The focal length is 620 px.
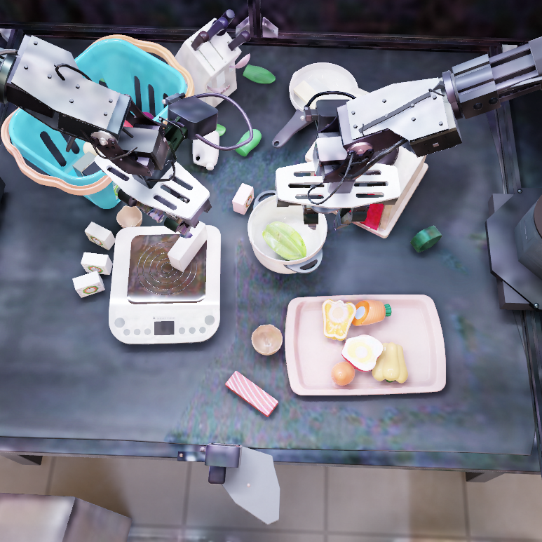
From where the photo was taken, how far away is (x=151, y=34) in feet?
3.725

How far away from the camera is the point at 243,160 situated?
3.377 feet

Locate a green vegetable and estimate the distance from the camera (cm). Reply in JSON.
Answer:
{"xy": [280, 239], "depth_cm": 91.5}

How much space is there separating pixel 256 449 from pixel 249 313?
0.650 ft

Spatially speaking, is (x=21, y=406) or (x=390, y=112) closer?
(x=390, y=112)

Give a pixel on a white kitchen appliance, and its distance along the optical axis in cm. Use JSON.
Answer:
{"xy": [190, 312], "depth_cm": 87.4}

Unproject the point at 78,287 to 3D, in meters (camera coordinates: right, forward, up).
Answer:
(-0.277, 0.897, -0.024)

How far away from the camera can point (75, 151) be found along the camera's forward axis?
41.04 inches

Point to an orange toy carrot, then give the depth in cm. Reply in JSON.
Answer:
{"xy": [376, 314], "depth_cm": 86.6}

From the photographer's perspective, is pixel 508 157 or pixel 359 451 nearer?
pixel 359 451

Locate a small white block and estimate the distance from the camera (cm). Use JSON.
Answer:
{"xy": [81, 284], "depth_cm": 89.9}

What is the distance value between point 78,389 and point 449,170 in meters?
0.670

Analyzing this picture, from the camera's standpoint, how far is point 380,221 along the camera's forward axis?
950 mm

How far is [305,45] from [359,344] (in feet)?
1.927

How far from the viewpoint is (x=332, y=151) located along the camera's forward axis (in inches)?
26.40

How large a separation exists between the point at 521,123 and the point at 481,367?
1.489 feet

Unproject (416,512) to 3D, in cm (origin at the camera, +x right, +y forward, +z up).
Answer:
(35.9, 148.2, -59.5)

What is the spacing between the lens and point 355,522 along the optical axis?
1.475 meters

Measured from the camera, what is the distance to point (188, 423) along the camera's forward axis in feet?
2.735

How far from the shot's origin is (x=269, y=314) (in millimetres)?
905

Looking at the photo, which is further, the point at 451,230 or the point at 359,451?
the point at 451,230
